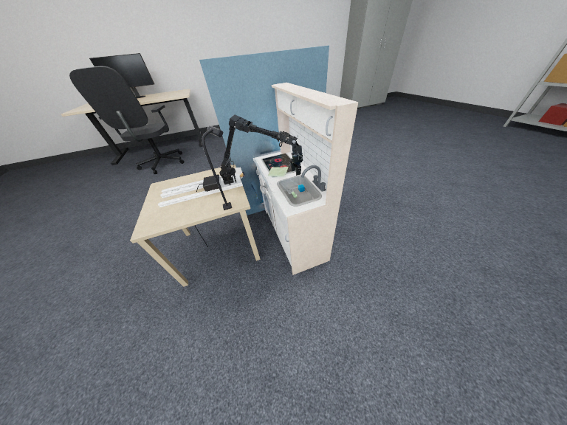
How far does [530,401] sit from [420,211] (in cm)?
111.0

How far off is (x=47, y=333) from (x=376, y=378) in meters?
1.79

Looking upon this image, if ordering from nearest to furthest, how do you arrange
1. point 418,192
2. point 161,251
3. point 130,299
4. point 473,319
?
point 473,319 → point 130,299 → point 161,251 → point 418,192

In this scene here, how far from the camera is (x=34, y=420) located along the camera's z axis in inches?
30.23

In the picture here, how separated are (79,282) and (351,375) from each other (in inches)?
71.78

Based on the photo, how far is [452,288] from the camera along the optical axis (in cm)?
102.6

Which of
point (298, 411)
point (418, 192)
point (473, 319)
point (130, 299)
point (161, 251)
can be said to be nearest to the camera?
point (298, 411)

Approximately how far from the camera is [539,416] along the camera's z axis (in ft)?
2.19

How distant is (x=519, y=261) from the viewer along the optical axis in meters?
1.11

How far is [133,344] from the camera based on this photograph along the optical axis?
945mm

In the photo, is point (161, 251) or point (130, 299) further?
point (161, 251)

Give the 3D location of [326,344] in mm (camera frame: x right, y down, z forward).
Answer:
(216, 659, 881)

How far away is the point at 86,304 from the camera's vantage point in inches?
44.46

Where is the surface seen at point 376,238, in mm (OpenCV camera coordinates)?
(701, 197, 1321)

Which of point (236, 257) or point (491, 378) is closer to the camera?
point (491, 378)

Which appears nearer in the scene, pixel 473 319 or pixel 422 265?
pixel 473 319

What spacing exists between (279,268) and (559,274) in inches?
65.23

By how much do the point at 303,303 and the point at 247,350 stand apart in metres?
0.37

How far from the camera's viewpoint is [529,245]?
46.58 inches

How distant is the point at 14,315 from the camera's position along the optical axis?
3.655 feet

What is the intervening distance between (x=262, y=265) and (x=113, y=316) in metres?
0.93

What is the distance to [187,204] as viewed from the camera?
0.97 m

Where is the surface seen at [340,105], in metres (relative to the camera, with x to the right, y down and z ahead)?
(0.183, -0.344, 0.563)
